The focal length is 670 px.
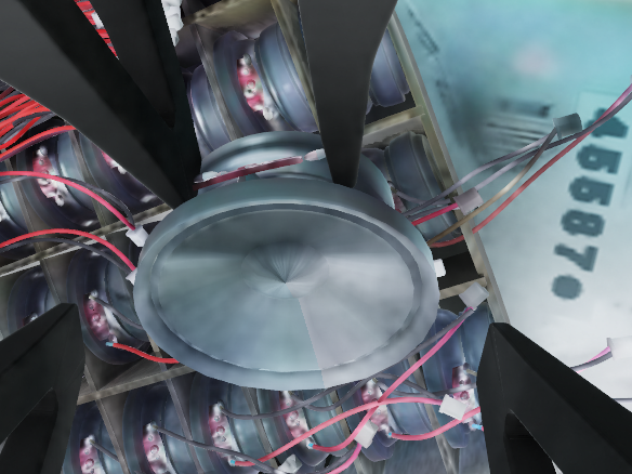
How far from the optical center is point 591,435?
8.2 cm

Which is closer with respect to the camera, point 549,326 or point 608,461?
point 608,461

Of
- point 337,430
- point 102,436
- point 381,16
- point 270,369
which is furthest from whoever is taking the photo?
point 102,436

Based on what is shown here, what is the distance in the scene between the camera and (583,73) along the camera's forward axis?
0.853 ft

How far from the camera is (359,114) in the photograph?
92 mm

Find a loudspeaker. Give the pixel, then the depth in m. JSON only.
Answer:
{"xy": [223, 408], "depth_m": 0.258}

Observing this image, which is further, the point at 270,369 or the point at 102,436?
the point at 102,436

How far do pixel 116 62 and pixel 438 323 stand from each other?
0.594 feet

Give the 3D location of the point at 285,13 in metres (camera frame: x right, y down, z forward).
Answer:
(-0.011, -0.078, 0.227)

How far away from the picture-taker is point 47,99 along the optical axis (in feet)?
0.272

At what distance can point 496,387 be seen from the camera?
11.3 cm

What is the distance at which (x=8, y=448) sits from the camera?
0.330ft

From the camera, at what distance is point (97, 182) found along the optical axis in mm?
252

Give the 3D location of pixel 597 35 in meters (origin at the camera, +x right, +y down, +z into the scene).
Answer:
(0.106, -0.077, 0.257)

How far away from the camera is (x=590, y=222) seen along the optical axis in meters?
0.268

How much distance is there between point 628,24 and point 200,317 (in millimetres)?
209

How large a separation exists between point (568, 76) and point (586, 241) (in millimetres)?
64

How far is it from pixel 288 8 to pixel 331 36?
0.171 metres
